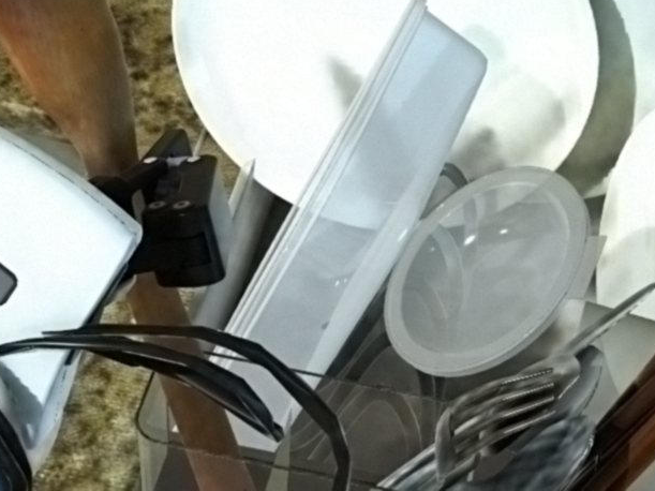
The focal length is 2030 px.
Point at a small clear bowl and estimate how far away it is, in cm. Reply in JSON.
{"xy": [446, 285], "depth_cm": 83.7}
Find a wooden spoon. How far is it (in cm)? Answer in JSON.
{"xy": [60, 19], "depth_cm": 71.2}
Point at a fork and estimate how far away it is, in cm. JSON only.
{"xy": [448, 447], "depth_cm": 74.7}
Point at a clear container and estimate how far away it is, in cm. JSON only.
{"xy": [401, 163], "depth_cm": 82.3}
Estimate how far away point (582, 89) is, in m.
0.97
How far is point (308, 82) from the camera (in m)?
1.01
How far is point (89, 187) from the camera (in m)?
0.57
